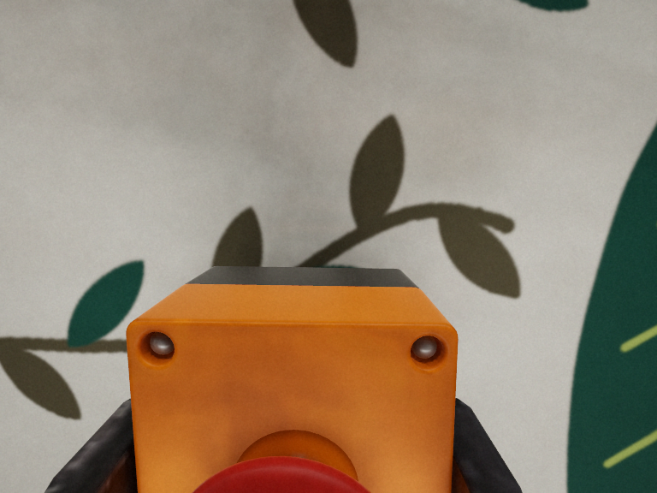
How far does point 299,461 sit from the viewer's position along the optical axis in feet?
0.240

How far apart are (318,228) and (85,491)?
123 millimetres

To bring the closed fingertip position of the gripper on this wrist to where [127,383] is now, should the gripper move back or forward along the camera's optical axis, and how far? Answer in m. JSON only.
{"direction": "forward", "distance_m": 0.071}

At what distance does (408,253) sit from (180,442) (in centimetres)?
12.0

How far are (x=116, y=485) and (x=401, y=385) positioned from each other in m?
0.064

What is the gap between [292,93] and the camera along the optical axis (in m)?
0.177

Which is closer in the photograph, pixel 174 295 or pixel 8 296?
pixel 174 295

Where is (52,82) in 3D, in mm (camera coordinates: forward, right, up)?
(179, -115, 69)

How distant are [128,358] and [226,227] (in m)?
0.099

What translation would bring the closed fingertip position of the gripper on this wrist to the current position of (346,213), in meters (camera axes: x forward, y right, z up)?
(0.057, 0.016, 0.065)

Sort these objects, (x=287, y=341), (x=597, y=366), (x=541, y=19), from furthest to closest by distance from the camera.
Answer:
1. (x=597, y=366)
2. (x=541, y=19)
3. (x=287, y=341)

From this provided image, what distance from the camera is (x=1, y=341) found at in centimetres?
19.4

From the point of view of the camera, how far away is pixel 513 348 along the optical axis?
192mm

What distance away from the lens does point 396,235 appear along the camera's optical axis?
185 millimetres

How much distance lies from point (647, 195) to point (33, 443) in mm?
298

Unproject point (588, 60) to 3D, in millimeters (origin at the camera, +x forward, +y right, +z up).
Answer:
(173, 105, 75)

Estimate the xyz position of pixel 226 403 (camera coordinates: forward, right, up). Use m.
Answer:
(0.094, -0.022, -0.034)

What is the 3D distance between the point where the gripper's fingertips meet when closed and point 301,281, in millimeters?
41

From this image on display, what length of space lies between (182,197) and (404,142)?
97mm

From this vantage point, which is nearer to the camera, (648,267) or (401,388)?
(401,388)

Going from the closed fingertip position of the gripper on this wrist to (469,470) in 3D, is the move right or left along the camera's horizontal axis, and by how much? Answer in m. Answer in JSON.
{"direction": "right", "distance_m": 0.038}

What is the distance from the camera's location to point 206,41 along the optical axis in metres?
0.175

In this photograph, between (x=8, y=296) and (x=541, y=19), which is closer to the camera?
(x=541, y=19)

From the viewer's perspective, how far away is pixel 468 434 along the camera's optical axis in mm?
105

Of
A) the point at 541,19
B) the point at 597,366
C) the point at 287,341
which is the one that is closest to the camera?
the point at 287,341

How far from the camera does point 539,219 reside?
183 mm

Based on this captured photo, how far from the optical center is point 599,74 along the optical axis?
0.573 ft
